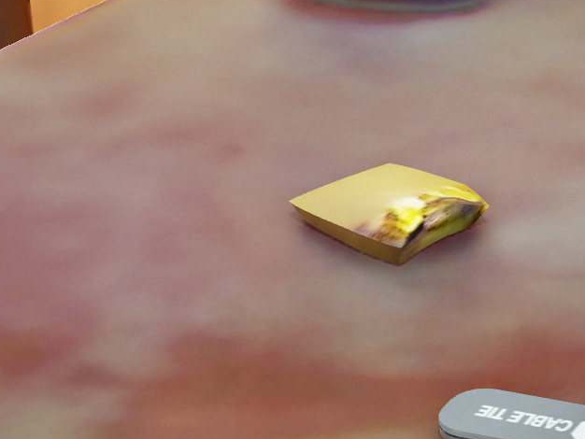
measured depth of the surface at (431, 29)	88.9 cm.
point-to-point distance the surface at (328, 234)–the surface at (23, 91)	15.3 cm.
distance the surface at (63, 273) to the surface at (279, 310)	6.7 cm.
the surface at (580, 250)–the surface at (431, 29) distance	16.7 cm.
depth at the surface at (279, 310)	72.6 cm.
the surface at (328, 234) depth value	76.3 cm.
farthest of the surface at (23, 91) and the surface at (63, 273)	The surface at (23, 91).
